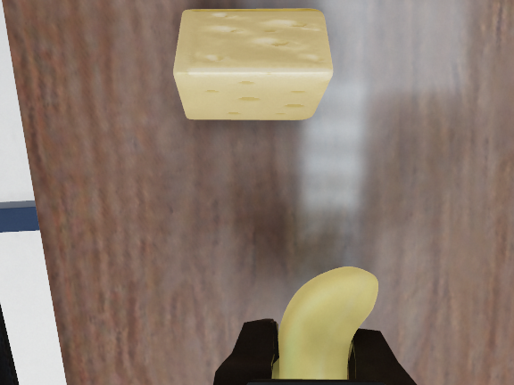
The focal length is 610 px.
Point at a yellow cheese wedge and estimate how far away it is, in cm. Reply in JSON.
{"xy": [229, 65], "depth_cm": 13.7}
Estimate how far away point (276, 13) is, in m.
0.181
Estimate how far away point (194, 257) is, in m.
0.216
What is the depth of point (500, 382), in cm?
23.3
